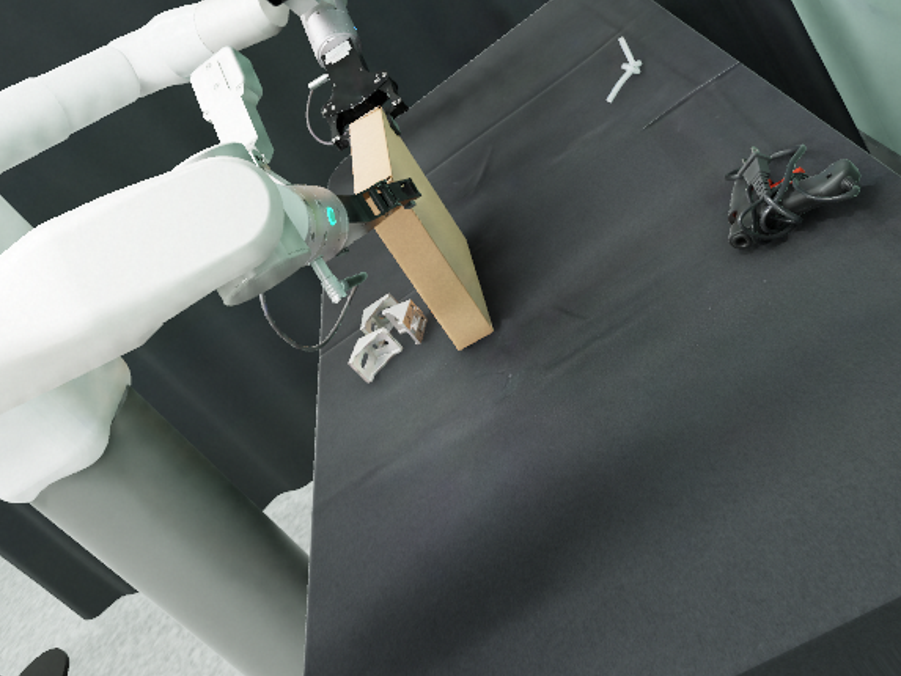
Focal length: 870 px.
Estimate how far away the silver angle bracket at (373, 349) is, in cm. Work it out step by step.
Real size ≈ 5.5 cm
Endpoints: (355, 370), (389, 334)
Size in pixels = √((389 − 355)² + (370 − 334)²) = 50 px
Distance = focal length × real size / size in pixels = 870 × 5.5 / 50 = 95.7 cm
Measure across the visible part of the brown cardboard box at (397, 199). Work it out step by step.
Real size ≈ 27.2 cm
Endpoints: (349, 124), (485, 335)
Size in pixels = √((485 − 349)² + (335 − 124)²) = 251 px
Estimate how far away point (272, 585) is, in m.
1.088
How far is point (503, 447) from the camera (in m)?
0.739
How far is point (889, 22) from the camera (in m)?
1.325
